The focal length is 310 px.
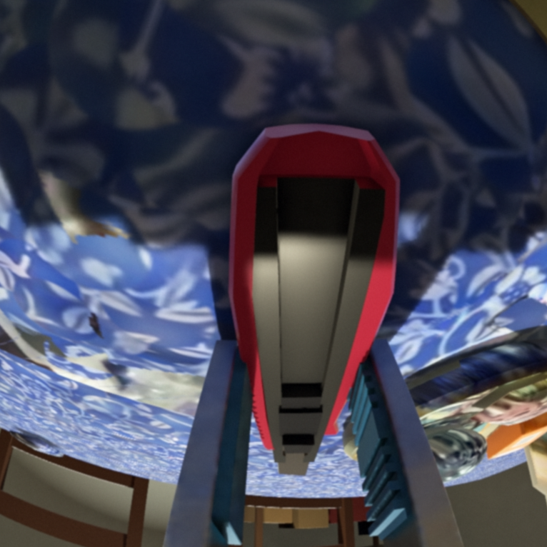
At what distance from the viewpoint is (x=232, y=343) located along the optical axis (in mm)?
79

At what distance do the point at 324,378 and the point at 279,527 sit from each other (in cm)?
183.6

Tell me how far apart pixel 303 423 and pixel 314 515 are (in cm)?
166.7

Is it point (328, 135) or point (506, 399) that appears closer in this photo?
point (328, 135)

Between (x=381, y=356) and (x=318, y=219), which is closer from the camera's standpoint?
(x=318, y=219)

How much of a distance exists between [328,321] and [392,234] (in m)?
0.03

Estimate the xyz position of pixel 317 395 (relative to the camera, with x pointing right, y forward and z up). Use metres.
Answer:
(0.013, 0.086, -0.036)

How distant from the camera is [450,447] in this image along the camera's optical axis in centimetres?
11.0

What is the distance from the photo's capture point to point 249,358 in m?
0.07

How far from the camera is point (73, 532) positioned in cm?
41.3

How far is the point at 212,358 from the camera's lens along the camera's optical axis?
0.244ft

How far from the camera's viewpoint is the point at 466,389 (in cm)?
8.4

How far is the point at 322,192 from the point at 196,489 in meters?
0.06

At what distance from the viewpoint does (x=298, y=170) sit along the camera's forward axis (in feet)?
0.15

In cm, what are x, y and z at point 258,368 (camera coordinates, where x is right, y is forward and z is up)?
(-0.4, 7.6, -2.4)

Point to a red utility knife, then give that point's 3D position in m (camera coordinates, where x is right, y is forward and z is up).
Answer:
[303, 243], at (0.005, 0.055, 0.005)

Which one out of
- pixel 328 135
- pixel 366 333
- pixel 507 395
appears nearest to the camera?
pixel 328 135

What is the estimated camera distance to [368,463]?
2.33 inches
